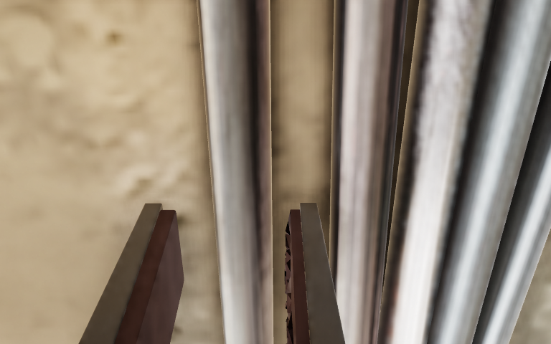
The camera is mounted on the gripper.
[request] Depth to the silver metal rod at x=245, y=141, please.
[reply] 9.3 cm
[request] camera distance: point x=491, y=319 less than point x=210, y=54?
[reply] no
[request] Tell me the distance from the camera to point x=229, y=103.
[reply] 8.9 cm
